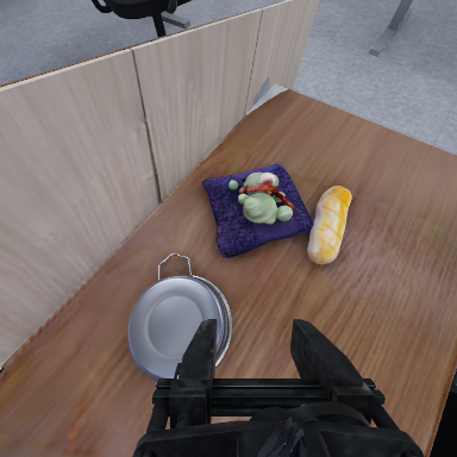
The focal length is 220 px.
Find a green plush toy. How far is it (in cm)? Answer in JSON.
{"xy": [265, 211], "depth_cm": 22.3}
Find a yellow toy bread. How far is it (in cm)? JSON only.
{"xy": [333, 226], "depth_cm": 22.9}
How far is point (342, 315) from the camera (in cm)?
22.0
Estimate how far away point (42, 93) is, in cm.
13.2
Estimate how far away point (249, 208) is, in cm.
21.6
